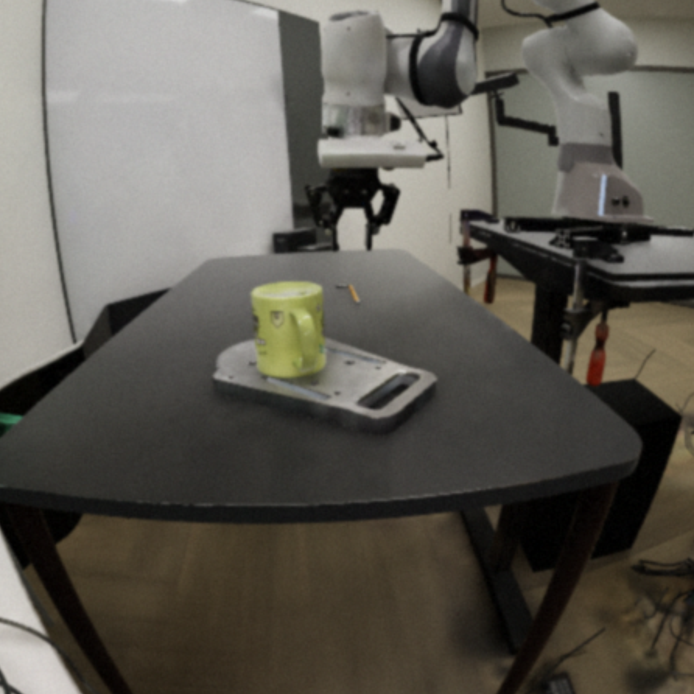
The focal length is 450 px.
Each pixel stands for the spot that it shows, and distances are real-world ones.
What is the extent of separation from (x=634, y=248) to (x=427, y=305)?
0.421m

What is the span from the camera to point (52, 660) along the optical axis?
0.193 m

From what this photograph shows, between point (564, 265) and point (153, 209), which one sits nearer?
point (564, 265)

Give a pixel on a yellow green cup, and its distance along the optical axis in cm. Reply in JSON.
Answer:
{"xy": [279, 344], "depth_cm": 49.8}

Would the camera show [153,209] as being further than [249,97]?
No

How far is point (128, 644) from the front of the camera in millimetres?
844

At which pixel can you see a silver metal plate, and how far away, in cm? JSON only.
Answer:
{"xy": [344, 368], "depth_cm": 53.8}

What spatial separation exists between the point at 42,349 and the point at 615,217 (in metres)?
1.679

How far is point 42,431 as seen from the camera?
0.414 m

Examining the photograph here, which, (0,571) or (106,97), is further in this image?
(106,97)

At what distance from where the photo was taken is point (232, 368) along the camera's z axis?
1.777ft

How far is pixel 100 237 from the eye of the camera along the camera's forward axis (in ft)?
4.554

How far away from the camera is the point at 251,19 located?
65.23 inches

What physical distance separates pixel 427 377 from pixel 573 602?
958mm

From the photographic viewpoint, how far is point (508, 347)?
2.100 ft

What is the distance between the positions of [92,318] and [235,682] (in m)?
1.275

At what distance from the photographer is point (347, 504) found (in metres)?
0.340

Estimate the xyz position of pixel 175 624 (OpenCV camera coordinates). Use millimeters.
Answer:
(-410, 720, 931)

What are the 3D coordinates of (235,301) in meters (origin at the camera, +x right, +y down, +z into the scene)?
(-0.238, -0.098, 0.933)
